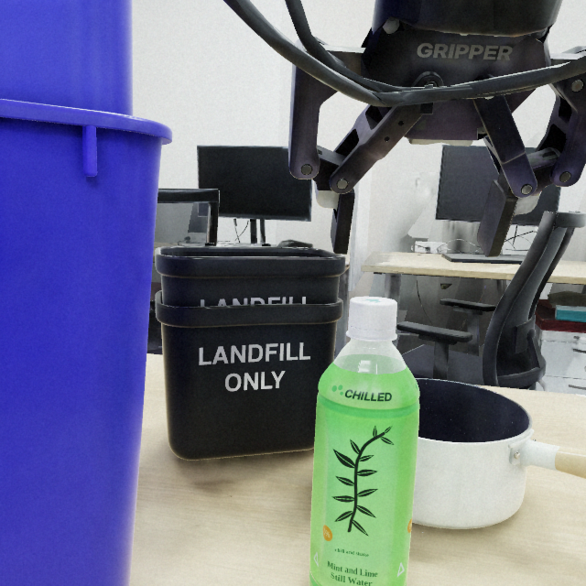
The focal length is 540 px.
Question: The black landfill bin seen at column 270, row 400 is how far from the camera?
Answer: 0.547 m

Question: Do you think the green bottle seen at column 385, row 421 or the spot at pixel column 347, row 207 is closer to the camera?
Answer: The spot at pixel column 347, row 207

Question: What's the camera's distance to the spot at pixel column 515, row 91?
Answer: 0.190 m

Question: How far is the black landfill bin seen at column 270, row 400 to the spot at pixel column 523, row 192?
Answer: 0.348 m

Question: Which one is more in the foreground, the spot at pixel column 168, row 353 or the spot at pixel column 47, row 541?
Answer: The spot at pixel column 47, row 541

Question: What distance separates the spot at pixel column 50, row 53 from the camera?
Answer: 0.256 m

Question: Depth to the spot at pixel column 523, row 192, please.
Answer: 0.267 m

